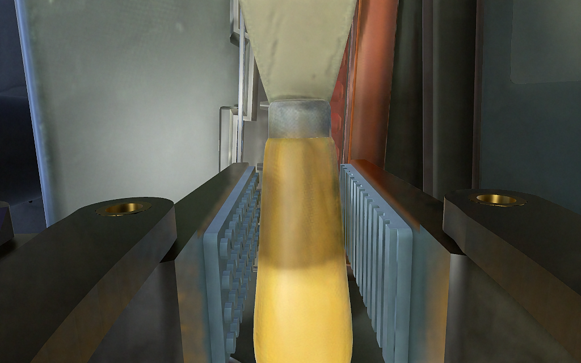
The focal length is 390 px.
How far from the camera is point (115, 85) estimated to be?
0.470ft

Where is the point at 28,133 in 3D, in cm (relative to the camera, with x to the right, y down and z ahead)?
(-33.7, -6.2, 49.8)

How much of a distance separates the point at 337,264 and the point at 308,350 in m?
0.025

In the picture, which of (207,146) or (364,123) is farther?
(207,146)

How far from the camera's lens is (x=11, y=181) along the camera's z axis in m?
0.469

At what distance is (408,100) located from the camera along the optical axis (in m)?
0.143

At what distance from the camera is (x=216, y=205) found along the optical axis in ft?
0.217

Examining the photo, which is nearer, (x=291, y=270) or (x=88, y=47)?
(x=291, y=270)

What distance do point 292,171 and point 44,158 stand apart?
4.24 inches

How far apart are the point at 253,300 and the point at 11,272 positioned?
13.5 centimetres

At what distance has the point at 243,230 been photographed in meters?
0.078

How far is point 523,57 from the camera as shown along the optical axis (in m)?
0.105

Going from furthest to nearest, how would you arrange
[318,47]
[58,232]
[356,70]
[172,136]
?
[172,136]
[356,70]
[318,47]
[58,232]

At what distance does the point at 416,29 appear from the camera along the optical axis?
0.138 meters

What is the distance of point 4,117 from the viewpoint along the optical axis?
0.473 metres

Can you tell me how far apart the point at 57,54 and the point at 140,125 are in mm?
39

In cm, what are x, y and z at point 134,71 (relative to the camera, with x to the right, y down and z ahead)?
(-5.7, -4.1, 14.2)
